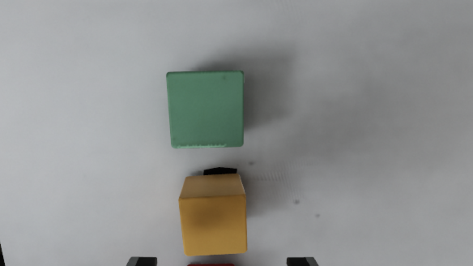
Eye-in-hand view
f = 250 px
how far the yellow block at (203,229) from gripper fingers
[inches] Around 1.3 inches to the yellow block at (203,229).
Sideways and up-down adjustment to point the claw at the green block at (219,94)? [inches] The offset is 0.0 inches left and 3.8 inches up.
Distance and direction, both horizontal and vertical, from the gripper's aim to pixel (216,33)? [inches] Approximately 0.1 inches left and 5.5 inches up.
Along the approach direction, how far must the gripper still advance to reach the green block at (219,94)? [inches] Roughly 1.2 inches ahead of the tips.
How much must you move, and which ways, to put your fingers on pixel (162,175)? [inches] Approximately 2.0 inches left, 1.1 inches up and 3.1 inches forward.
